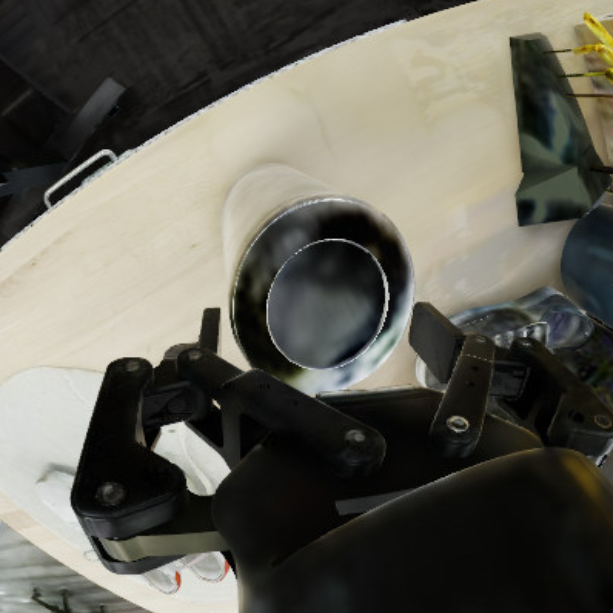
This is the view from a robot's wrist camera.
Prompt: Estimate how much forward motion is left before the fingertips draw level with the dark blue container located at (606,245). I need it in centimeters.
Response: 9.9 cm

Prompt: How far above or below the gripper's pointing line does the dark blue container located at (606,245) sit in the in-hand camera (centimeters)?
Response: up 1.2 cm

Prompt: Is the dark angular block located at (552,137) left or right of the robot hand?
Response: right

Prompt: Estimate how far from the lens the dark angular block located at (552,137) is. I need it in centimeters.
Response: 26.1 cm

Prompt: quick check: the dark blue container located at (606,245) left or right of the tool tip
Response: right

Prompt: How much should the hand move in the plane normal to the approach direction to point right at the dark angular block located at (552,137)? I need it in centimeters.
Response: right 26.4 cm; up 11.1 cm

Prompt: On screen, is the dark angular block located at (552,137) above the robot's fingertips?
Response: yes

